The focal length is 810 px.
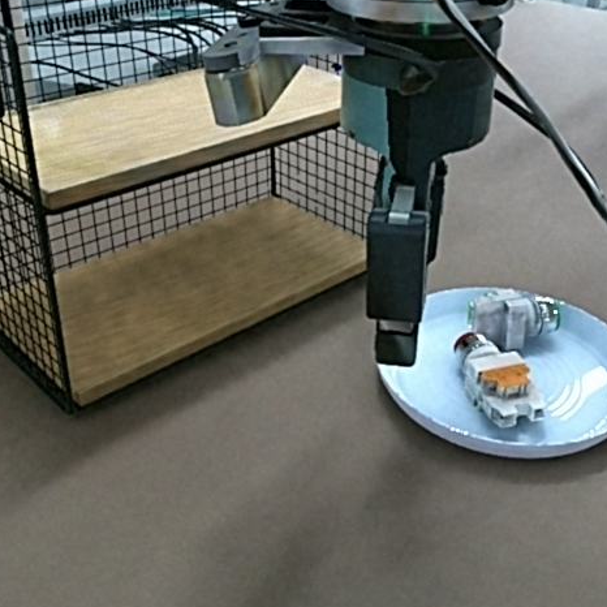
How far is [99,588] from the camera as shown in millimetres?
435

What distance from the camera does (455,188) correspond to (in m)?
0.865

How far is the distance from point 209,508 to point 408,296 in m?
0.188

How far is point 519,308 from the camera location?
0.584 metres

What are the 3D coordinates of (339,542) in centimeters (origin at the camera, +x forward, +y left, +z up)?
(45.9, -2.1, -13.3)

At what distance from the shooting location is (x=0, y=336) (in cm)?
62.0

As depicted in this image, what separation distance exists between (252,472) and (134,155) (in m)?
0.211

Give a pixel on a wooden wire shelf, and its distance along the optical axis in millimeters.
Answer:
(245, 287), 651 millimeters

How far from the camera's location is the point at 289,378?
58.5 centimetres

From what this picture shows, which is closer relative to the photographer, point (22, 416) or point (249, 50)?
point (249, 50)

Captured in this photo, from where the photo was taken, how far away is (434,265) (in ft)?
2.375

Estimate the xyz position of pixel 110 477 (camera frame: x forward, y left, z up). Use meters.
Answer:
(0.503, 0.116, -0.105)

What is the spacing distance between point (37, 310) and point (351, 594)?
1.089 feet

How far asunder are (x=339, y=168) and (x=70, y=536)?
1.809ft

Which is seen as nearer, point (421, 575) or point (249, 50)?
point (249, 50)

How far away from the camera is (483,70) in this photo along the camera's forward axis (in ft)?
1.198

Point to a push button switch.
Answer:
(491, 371)

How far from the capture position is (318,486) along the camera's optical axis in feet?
1.625

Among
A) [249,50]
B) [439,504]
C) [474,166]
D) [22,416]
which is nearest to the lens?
[249,50]
